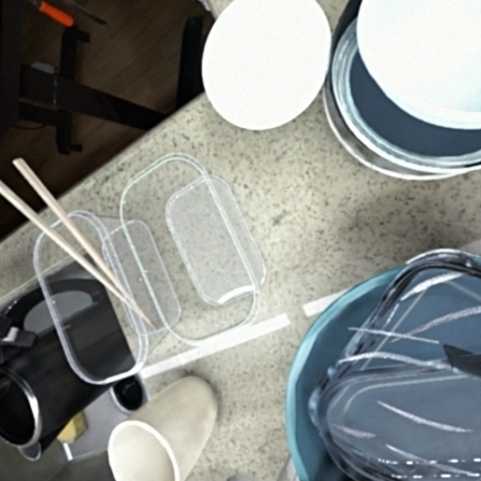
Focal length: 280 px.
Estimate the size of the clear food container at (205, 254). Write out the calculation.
True span ≈ 19.9 cm
Opposite edges: (157, 160), (231, 335)
Apparent span = √((231 - 157)² + (335 - 160)²) = 190 px
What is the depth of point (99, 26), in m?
1.502
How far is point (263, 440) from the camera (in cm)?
35.0
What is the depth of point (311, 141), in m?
0.309
